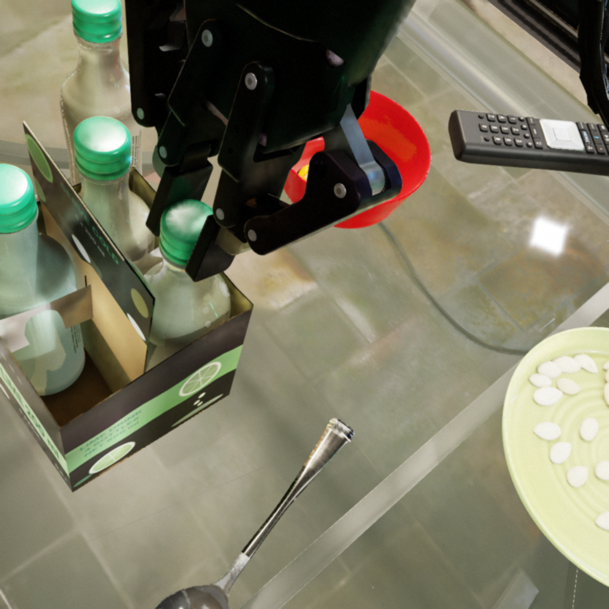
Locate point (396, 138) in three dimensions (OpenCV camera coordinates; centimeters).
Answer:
(7.3, -13.2, 55.7)

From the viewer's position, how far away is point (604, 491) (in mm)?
456

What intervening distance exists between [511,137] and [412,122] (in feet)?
0.334

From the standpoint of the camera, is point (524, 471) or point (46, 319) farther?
point (524, 471)

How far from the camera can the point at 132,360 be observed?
13.65 inches

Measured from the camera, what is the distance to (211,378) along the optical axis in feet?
1.298

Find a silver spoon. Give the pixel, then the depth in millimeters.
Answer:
(322,449), 432 millimeters

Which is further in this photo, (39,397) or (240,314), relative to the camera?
(240,314)

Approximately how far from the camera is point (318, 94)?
225 millimetres

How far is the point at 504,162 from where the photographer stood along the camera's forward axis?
0.590 m

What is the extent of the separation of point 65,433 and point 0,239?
0.089m

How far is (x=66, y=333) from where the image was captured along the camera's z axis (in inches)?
14.77

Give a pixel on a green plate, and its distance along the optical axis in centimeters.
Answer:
(554, 501), 44.5 centimeters

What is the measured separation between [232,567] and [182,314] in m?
0.144

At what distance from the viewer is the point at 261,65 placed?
0.231m

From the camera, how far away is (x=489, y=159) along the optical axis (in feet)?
1.924

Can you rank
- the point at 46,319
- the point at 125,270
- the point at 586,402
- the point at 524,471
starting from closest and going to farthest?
the point at 125,270
the point at 46,319
the point at 524,471
the point at 586,402

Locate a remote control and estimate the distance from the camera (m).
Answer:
(552,137), 0.597 m

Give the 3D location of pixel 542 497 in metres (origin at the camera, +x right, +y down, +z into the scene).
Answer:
(0.151, 0.122, 0.445)

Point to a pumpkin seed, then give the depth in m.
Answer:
[550,394], 0.484 m

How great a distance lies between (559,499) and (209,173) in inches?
12.08
